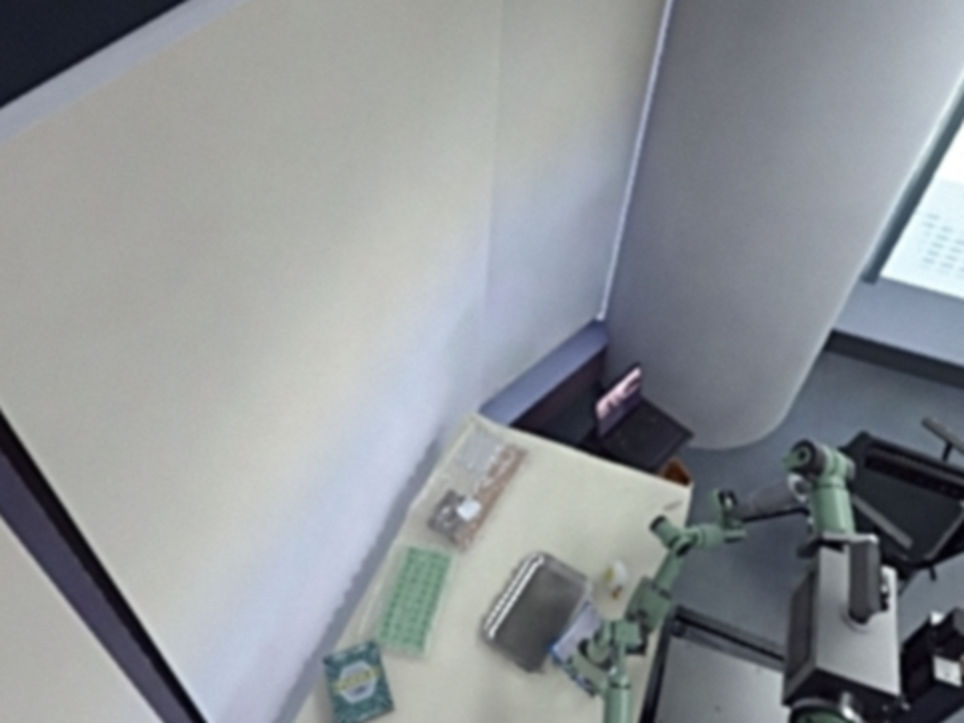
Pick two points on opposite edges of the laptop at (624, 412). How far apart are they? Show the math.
True size: about 33.1 cm
Edges: (605, 389), (661, 455)
Size in pixels = sqrt((661 - 605)^2 + (455 - 389)^2) = 87 px
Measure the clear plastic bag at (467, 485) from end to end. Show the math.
True size: about 40.8 cm
Edges: (433, 540), (502, 431)
Size in pixels = sqrt((502 - 433)^2 + (540 - 431)^2) = 129 px
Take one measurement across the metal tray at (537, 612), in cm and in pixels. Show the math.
True size: about 29.9 cm
Edges: (508, 659), (568, 567)
Size in pixels = sqrt((568 - 508)^2 + (659 - 567)^2) = 110 px
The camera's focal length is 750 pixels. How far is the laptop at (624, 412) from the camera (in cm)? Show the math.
Distance from the camera = focal length * true size / size in pixels = 750 * 33.1 / 87 = 285.3 cm
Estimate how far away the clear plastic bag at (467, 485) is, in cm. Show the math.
Distance from the camera = focal length * true size / size in pixels = 750 * 40.8 / 129 = 237.2 cm
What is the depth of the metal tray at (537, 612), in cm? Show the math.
Distance from the camera = focal length * true size / size in pixels = 750 * 29.9 / 110 = 203.9 cm
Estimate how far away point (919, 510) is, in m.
2.75
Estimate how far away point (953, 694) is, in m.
1.59
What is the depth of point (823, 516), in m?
1.80
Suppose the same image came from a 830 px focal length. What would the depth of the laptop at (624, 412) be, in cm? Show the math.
Distance from the camera = focal length * true size / size in pixels = 830 * 33.1 / 87 = 315.8 cm
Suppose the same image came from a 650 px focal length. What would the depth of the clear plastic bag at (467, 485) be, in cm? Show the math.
Distance from the camera = focal length * true size / size in pixels = 650 * 40.8 / 129 = 205.6 cm
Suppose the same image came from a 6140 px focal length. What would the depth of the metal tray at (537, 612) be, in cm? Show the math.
Distance from the camera = focal length * true size / size in pixels = 6140 * 29.9 / 110 = 1669.0 cm
